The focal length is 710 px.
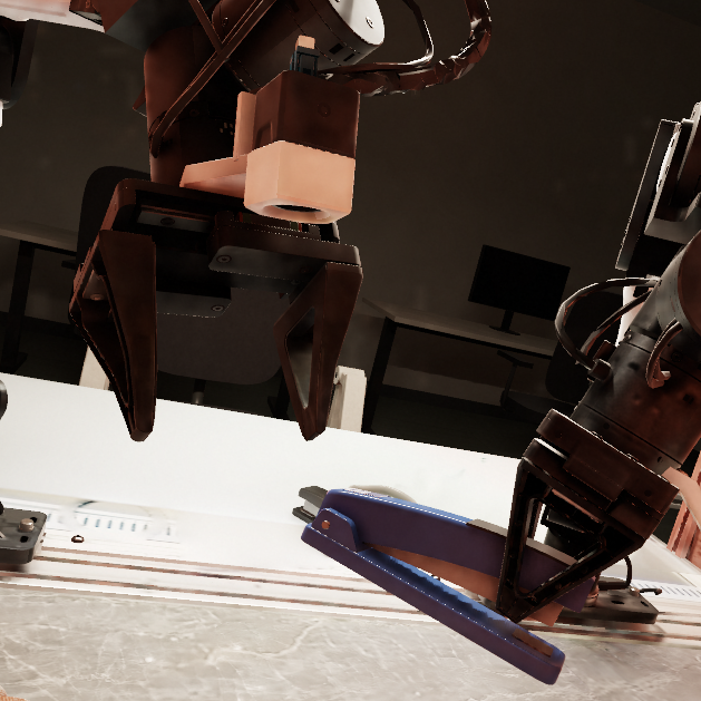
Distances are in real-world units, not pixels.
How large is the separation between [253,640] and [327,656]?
0.060 meters

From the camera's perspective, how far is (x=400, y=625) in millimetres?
631

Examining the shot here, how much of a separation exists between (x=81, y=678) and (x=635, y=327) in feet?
1.359

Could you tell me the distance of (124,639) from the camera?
1.721ft

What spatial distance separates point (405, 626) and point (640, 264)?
0.374 meters

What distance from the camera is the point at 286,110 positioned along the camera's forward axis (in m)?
0.244

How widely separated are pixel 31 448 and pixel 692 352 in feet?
2.411

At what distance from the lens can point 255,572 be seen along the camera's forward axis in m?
0.668

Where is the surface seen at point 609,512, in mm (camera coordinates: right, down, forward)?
(118, 74, 321)

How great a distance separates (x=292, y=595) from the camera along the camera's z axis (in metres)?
0.642

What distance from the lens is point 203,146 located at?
1.082 feet

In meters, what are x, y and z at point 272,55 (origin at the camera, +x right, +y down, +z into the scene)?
(-0.035, -0.132, 0.321)

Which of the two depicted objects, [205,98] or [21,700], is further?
[21,700]

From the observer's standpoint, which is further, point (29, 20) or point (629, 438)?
point (29, 20)

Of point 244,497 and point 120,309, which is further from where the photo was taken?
point 244,497

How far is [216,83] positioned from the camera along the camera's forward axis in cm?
34.7

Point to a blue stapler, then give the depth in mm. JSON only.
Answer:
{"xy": [461, 553], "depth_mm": 368}

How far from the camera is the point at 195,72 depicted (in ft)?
1.138
